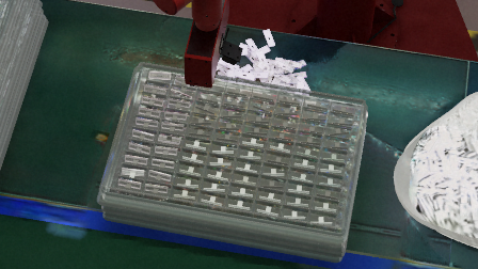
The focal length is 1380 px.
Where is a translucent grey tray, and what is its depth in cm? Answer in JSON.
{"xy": [333, 244], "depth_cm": 214.7}
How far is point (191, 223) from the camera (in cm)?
217.5
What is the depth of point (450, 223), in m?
2.22
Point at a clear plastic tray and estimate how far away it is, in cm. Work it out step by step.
Position in the image: (248, 216)
Edges: (117, 127), (357, 169)
Span in the image = √((357 − 117)² + (169 − 127)²) = 244 px
Actual span ≈ 38.7 cm
Distance from the camera = focal length × actual span ÷ span in the image = 1380 × 38.7 ÷ 244 = 218.9 cm
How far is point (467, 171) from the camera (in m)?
2.27
